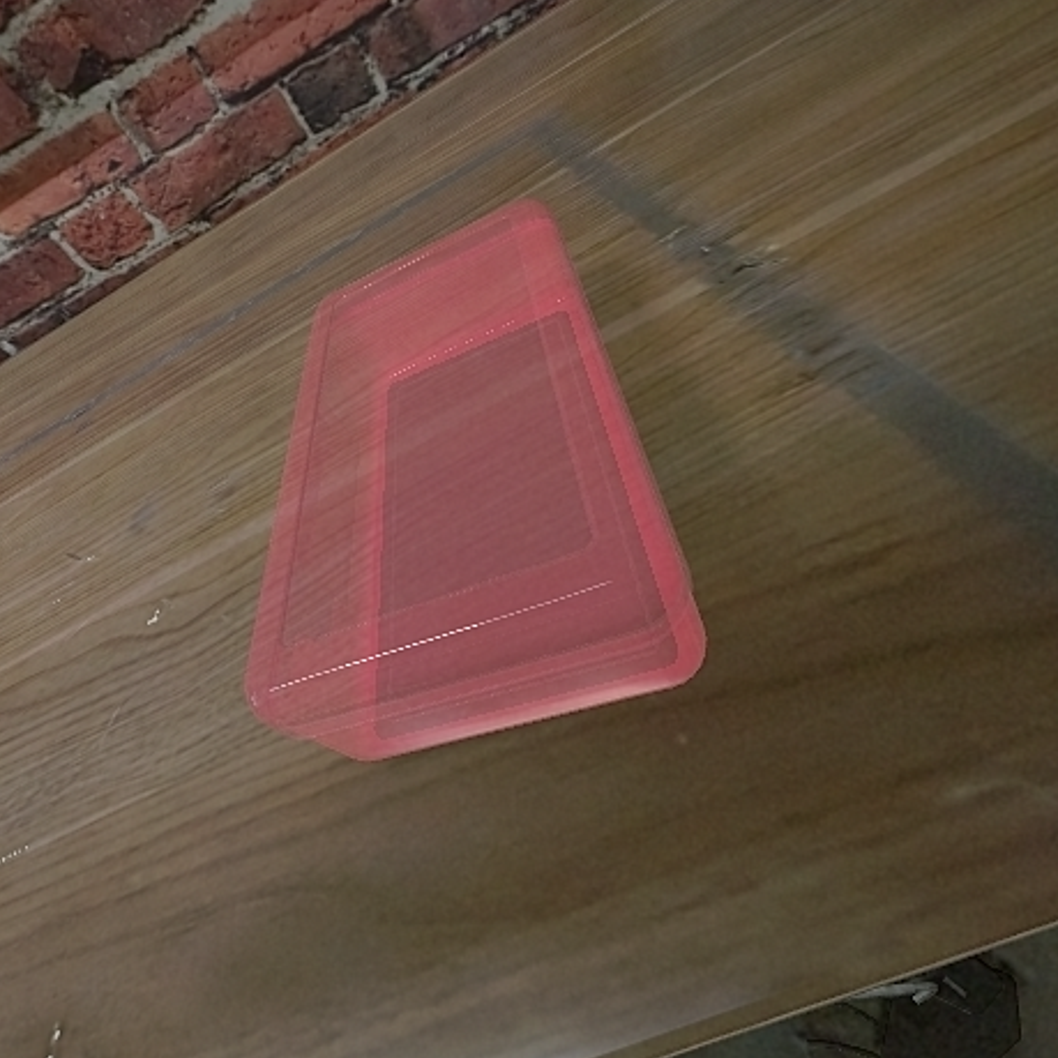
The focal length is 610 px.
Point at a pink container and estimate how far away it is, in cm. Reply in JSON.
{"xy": [469, 522], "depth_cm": 15.8}
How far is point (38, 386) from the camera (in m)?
0.608
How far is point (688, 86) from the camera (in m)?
0.383
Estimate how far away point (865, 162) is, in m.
0.265
